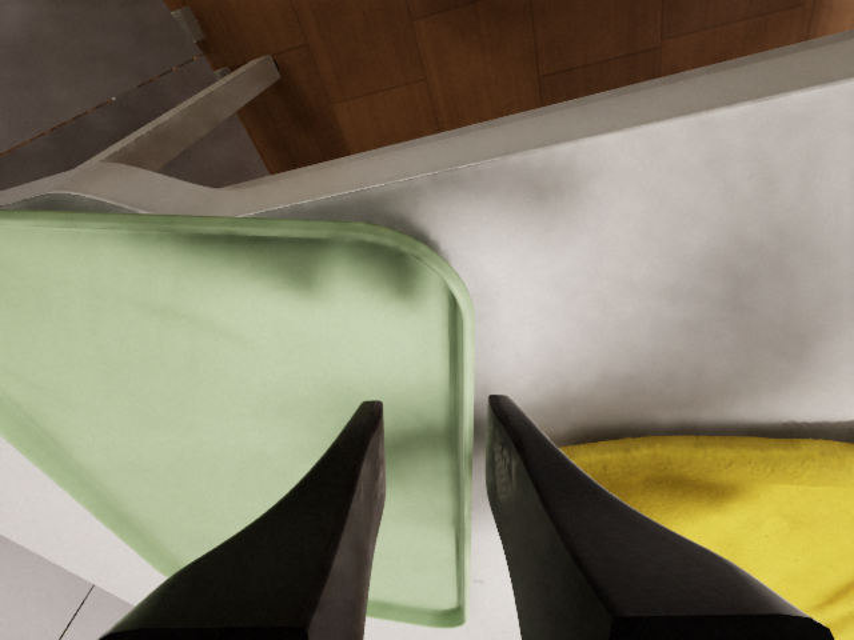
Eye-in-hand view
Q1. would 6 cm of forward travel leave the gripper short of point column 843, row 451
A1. no

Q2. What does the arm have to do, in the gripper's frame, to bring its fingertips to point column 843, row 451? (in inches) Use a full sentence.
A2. The fingertips will meet point column 843, row 451 after a gripper-frame move of 5.8 in to the right, 1.4 in down and 1.4 in forward.

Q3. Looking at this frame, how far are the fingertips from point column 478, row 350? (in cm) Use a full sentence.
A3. The gap from the gripper tips to point column 478, row 350 is around 6.4 cm.

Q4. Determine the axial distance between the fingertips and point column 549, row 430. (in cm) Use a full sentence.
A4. The remaining forward travel before the fingers are even with point column 549, row 430 is 7.0 cm.

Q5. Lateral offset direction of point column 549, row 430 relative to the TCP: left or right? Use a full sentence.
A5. To bring the tool in line with point column 549, row 430, nudge it right.

